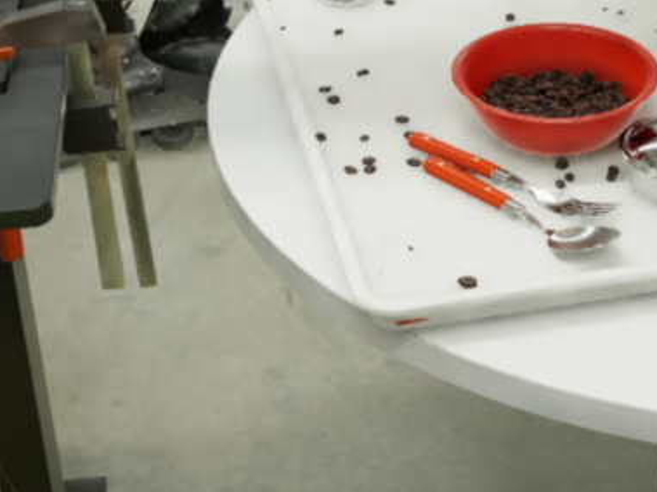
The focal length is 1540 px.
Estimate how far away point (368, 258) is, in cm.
112.0
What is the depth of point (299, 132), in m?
1.235
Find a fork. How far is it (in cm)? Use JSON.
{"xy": [498, 174], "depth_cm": 119.0}
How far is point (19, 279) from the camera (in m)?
1.359
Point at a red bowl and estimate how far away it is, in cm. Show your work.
Position in the image: (520, 45)
Opposite edges: (458, 89), (655, 89)
Size in pixels = 655 − 458 = 197 px
Real size ≈ 15.1 cm
Depth = focal length × real size ÷ size in pixels = 1540 × 15.1 ÷ 197 = 118.0 cm
